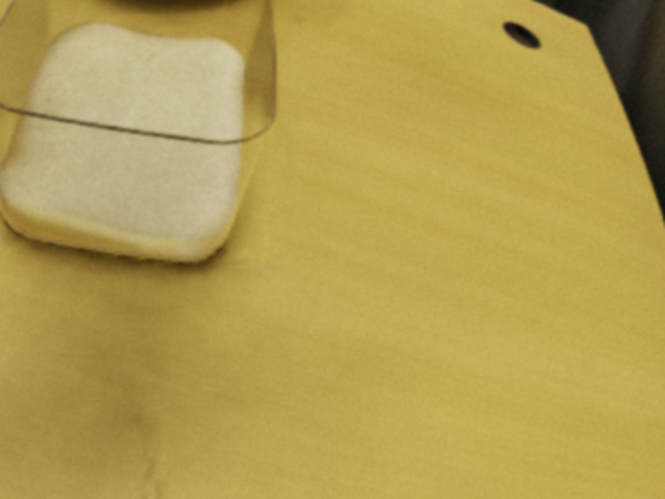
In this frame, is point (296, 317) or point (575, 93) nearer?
point (296, 317)

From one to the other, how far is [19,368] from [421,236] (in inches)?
11.81

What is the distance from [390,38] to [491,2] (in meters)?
0.259

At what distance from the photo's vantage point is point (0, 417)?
0.924ft

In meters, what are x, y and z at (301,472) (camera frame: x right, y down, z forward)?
(-0.014, 0.124, 0.325)

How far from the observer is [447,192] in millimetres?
508

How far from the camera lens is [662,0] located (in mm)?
776

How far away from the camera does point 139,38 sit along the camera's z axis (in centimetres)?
43.7

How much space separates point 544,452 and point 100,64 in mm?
419

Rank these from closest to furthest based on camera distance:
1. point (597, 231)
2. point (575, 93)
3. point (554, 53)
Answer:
point (597, 231) → point (575, 93) → point (554, 53)

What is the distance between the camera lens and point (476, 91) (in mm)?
626

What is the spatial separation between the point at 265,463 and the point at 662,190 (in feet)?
2.039

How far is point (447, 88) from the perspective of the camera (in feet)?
2.003

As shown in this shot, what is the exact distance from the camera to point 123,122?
386 mm

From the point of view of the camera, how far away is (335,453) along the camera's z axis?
1.112ft

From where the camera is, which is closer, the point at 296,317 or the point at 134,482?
the point at 134,482

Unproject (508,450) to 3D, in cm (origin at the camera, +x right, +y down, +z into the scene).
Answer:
(11.8, 13.1, 37.8)

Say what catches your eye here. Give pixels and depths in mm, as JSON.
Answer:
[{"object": "clear plastic container", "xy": [163, 221], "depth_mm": 334}]
